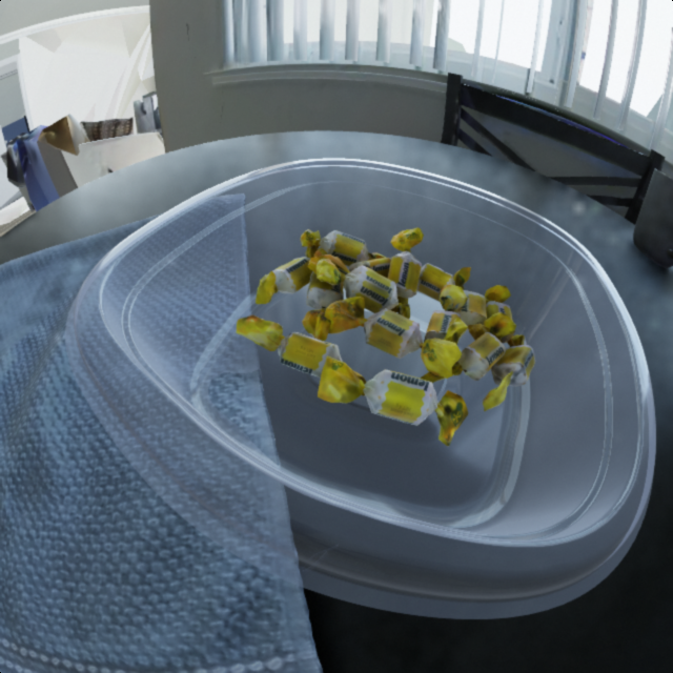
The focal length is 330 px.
What distance separates the chair @ <553, 131> from the camera (centimetres)? No need to be exact.
about 47 cm
What distance separates pixel <147, 495> from the camera (centimetres)? No need to be exact.
about 9 cm
What distance separates pixel <83, 257> from the camera (centimetres)? No need to be exact.
about 19 cm
What distance separates the sweet @ <443, 326> from the camera (centimetres)? No need to be exact.
about 14 cm
What distance separates pixel <552, 620> from the camera (centimetres)? No need to be exact.
about 6 cm
What distance separates pixel <109, 587> from the camera (centimetres)? No need to be exact.
about 6 cm
what is distance of pixel <467, 640> to the camera
Give it in centimetres. No need to be exact.
about 6 cm
